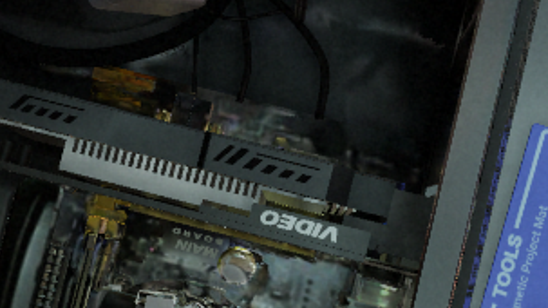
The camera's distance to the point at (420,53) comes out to 593 millimetres.
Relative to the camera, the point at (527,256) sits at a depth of 604 millimetres.
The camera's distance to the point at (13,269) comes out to 605 millimetres.
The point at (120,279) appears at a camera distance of 568 millimetres.
